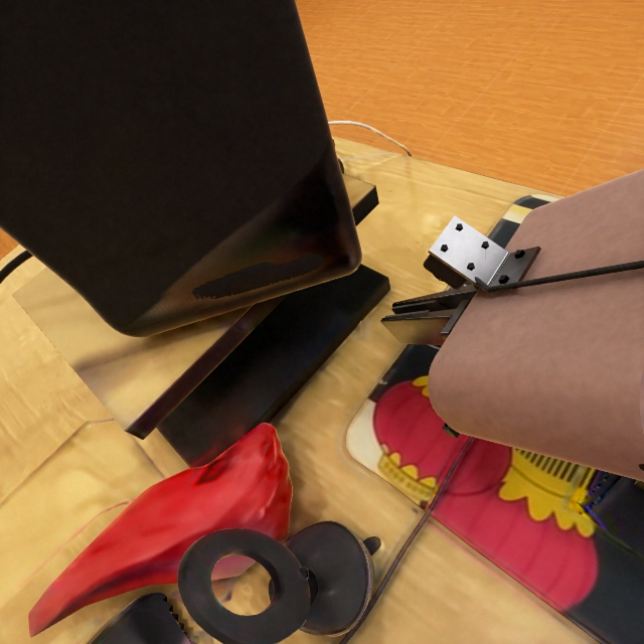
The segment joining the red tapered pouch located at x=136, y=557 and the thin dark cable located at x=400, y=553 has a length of 0.17 m.
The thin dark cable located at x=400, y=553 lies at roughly 0.27 m from the camera.
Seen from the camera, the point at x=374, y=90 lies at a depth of 1.94 m.
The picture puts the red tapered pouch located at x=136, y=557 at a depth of 0.28 m.
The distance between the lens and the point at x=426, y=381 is 0.33 m.
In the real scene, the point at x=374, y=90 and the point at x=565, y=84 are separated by 0.77 m, point to point.
